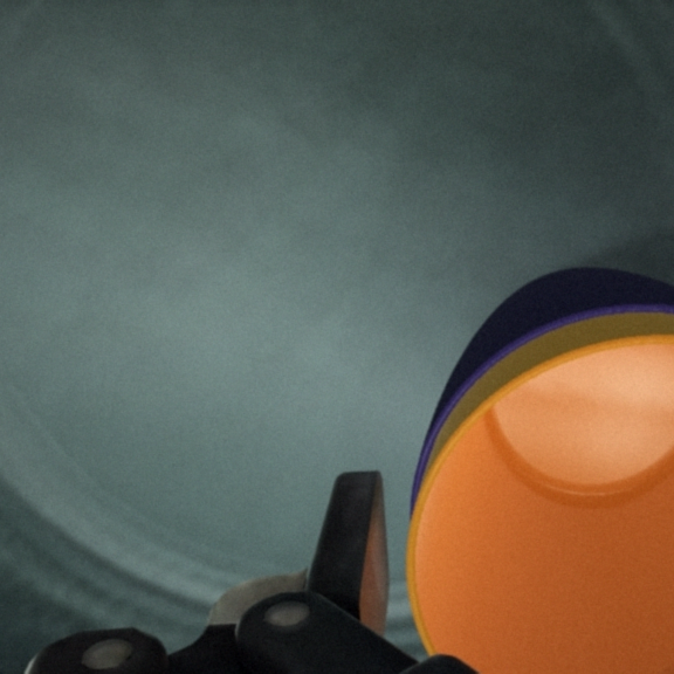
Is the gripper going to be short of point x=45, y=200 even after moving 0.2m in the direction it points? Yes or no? no
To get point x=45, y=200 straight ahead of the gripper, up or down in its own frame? up
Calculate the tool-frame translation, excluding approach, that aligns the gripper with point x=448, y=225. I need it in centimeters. left: 3.3cm, up: 2.6cm
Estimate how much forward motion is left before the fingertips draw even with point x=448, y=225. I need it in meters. approximately 0.083m
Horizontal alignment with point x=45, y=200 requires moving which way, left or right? left
